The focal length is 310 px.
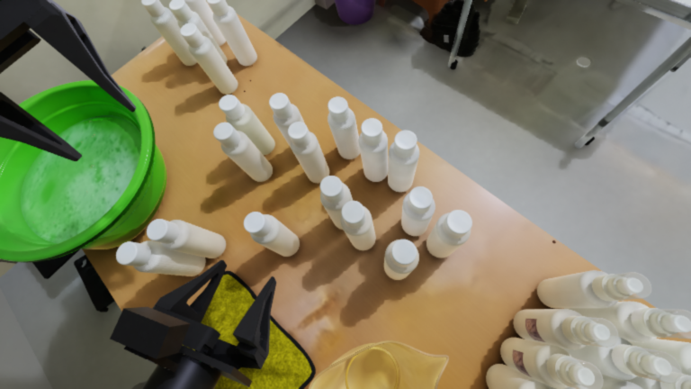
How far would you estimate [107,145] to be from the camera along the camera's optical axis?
49.1cm

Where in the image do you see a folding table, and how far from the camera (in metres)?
(635, 93), 0.939 metres

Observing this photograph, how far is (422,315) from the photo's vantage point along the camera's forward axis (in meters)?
0.412

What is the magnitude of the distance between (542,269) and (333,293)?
282mm

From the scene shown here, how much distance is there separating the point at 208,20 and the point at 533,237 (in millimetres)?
652

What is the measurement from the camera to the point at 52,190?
1.550 feet

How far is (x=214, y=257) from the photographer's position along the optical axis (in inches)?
18.47

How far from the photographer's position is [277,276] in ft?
1.486

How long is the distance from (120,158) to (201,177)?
0.117m

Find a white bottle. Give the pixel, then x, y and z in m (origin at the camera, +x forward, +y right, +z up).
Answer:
(447, 231), at (0.328, 0.107, -0.039)

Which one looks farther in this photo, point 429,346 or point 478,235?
point 478,235

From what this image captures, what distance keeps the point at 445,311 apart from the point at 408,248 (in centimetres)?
15.6

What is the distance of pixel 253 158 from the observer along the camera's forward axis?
44.3 centimetres

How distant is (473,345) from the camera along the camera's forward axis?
39.3 centimetres

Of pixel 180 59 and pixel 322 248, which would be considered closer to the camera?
pixel 322 248

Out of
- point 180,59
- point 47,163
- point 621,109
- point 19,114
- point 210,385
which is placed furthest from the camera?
point 621,109

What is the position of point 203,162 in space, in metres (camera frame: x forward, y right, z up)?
(0.536, -0.244, 0.055)

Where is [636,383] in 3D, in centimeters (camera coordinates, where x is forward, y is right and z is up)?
(28.7, 26.9, -17.4)

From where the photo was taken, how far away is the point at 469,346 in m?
0.394
